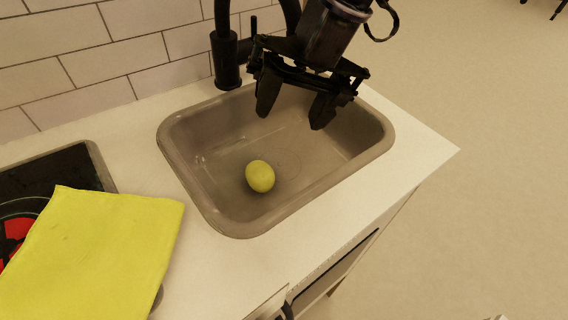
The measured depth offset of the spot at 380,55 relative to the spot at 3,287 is 1629 millimeters.
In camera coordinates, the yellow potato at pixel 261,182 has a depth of 309 millimeters.
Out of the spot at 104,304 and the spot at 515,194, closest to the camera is the spot at 104,304.
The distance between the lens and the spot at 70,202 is 223 millimeters.
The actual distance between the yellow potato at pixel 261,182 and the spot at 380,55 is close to 1795 millimeters.
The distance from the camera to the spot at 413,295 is 854 millimeters.
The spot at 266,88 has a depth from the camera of 216 millimeters.
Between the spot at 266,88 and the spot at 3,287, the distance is 227 millimeters.
